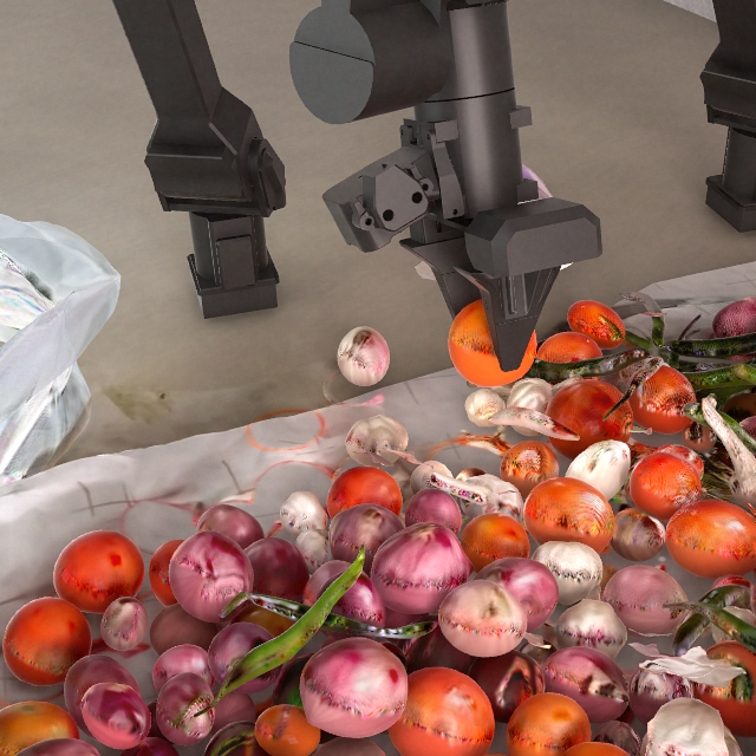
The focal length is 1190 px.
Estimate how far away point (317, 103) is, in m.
0.598
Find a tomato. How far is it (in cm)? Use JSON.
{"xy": [471, 359], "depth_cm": 68.9}
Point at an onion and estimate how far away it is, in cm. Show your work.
Pixel: (353, 706)
Edge pixels: (300, 688), (407, 688)
Apparent size = 407 - 300 = 107 px
True size: about 4.9 cm
Depth = focal length * true size / apparent size = 1190 * 4.9 / 107 = 54.5 cm
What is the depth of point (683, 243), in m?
1.012
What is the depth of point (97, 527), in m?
0.709
